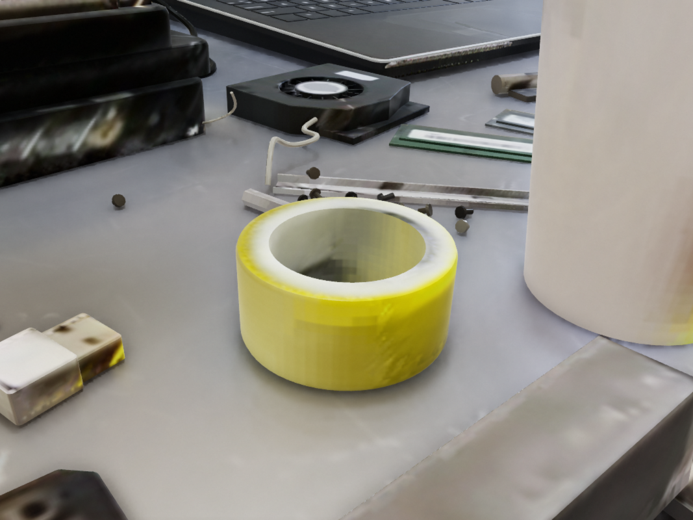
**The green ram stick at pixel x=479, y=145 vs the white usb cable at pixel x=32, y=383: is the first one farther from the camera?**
Yes.

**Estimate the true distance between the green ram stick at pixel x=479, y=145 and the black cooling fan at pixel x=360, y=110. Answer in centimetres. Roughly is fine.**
5 centimeters.

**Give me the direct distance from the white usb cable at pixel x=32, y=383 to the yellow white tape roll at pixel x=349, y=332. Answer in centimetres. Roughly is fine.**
6 centimeters.

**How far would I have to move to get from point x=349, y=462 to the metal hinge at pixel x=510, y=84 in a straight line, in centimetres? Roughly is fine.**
26 centimeters.

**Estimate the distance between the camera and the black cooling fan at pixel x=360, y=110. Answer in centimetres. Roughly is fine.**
27 centimeters.

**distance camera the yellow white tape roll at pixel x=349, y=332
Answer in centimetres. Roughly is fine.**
13 centimeters.

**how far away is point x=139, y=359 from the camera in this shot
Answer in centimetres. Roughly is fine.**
14 centimeters.

